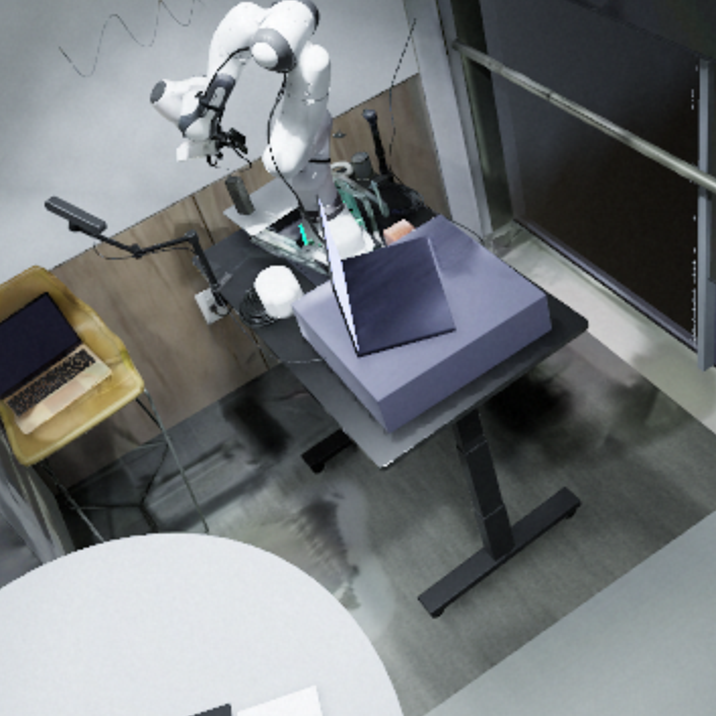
Next: the laptop at x=21, y=372 or the spot at x=226, y=491, which is closer to the camera?

The laptop at x=21, y=372.

Next: the dark tilted panel at x=388, y=293 or the yellow chair at x=78, y=418, which is closer to the camera?

The dark tilted panel.

Next: the spot at x=256, y=570 or the spot at x=199, y=112, which is closer to the camera?

The spot at x=256, y=570.

Next: the spot at x=646, y=542 or the large flat box at x=506, y=323, which is closer to the camera?

The large flat box at x=506, y=323.

the depth at the spot at x=220, y=228?

331 cm.

